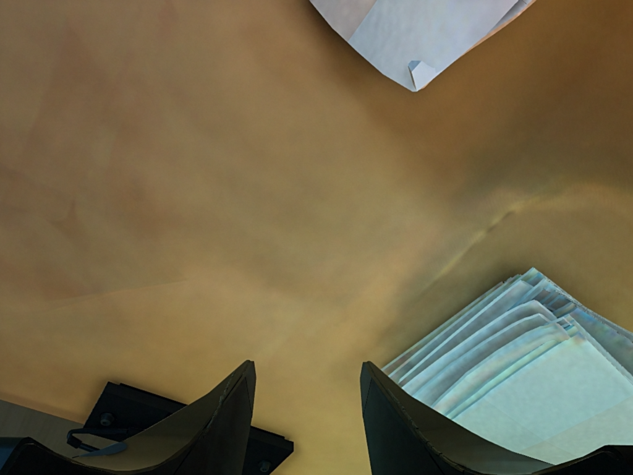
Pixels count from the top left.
depth of pixel column 463, row 136
[meters] Leave out the unit. -> 0.269
I'm trying to figure out how much farther back pixel column 222, row 301 is than pixel column 525, row 339. Any idea, in meters? Leave out the unit. -> 0.068
Please report the distance between the lens and pixel column 468, row 407. [meters] Leave out the unit. -> 0.300
From the camera, how far is pixel column 254, row 204, in meters? Leave out the unit. -> 0.289
Guess how far pixel column 289, row 311 is from the lens. [meters] Leave out the unit. -> 0.345
